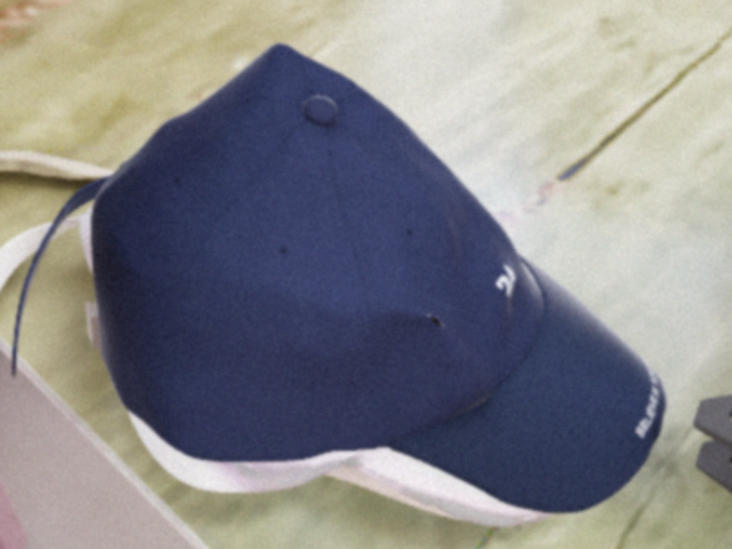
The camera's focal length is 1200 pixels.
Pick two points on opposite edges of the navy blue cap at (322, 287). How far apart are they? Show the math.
Real size ~ 28.9 cm
Opposite edges: (89, 183), (657, 438)
Size in the image = sqrt((657 - 89)**2 + (438 - 183)**2) = 623 px
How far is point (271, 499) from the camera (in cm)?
60.2
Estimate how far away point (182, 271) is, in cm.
50.1
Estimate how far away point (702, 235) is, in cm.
69.0
